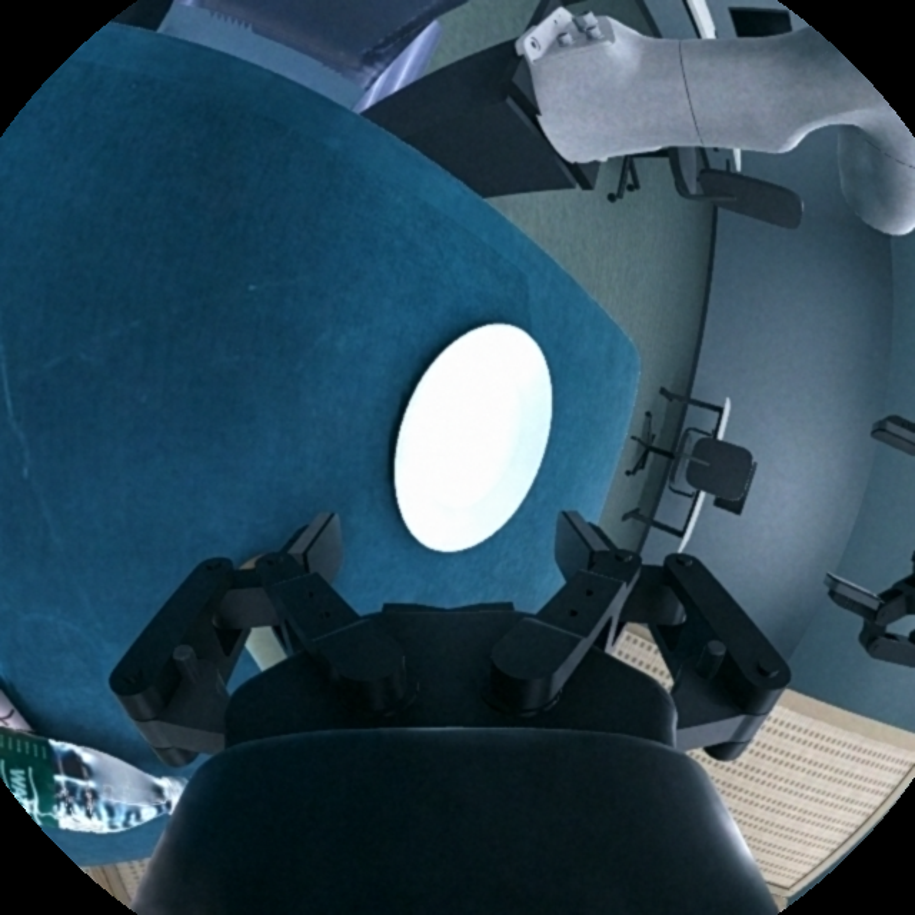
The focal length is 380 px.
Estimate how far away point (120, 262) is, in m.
0.11
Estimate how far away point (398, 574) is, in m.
0.32
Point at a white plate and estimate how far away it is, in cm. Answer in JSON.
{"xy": [451, 418], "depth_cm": 30.8}
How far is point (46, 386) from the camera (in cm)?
10.0
